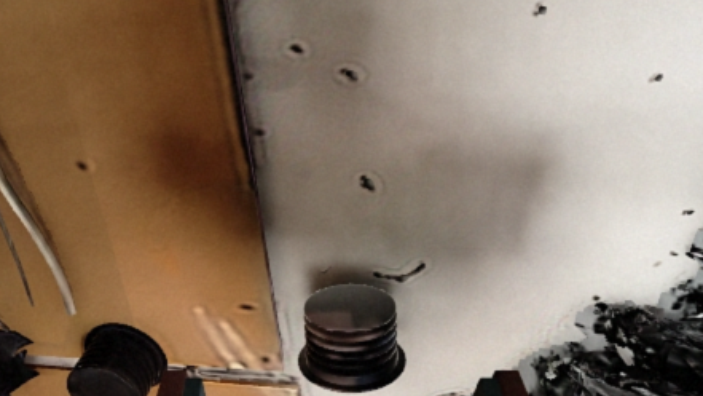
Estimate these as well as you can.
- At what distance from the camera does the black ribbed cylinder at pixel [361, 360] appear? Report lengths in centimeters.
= 18.4
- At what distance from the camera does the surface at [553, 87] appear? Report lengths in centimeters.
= 17.0
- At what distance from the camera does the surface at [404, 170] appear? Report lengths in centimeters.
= 18.7
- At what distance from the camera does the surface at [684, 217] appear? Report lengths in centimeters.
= 18.5
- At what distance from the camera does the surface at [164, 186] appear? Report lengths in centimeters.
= 19.4
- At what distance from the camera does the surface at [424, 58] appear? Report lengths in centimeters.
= 17.0
